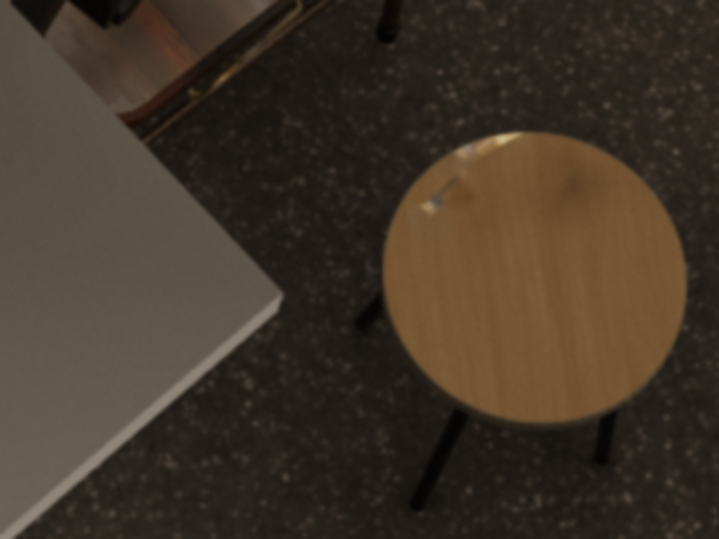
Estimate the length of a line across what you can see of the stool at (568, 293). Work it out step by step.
Real size ≈ 33.6 cm
Endpoints: (393, 338), (686, 264)
Size in pixels = √((686 − 393)² + (338 − 264)²) = 302 px
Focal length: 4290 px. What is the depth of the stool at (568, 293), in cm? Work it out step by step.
Distance = focal length × real size ÷ size in pixels = 4290 × 33.6 ÷ 302 = 477.3 cm
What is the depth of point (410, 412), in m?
5.108
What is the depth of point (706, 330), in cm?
516.1
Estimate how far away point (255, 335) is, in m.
5.133
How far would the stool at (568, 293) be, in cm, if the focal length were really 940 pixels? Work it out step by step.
Distance = focal length × real size ÷ size in pixels = 940 × 33.6 ÷ 302 = 104.6 cm
